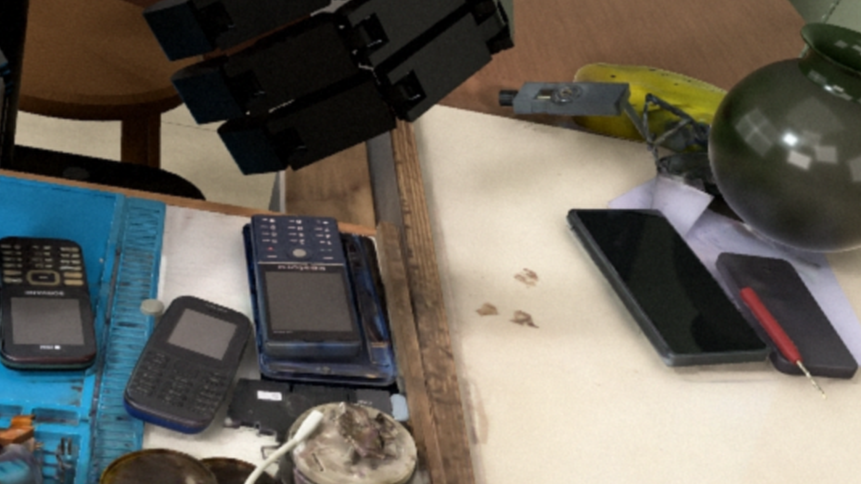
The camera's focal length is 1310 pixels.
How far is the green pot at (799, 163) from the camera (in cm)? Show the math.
Actual span: about 17.4 cm
Edge pixels: (816, 22), (816, 252)
Span in pixels = 252 - 22 = 230 px
Depth = focal length * actual span / span in pixels = 1310 * 17.4 / 230 = 99.1 cm
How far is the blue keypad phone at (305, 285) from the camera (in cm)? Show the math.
Actual span: about 5.3 cm
Edge pixels: (257, 291), (349, 281)
Span in pixels = sqrt((349 - 257)^2 + (291 - 281)^2) = 93 px
Depth = focal length * actual span / span in pixels = 1310 * 5.3 / 93 = 74.7 cm
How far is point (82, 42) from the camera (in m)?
1.65
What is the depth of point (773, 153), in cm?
93.6
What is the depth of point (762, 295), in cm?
91.1
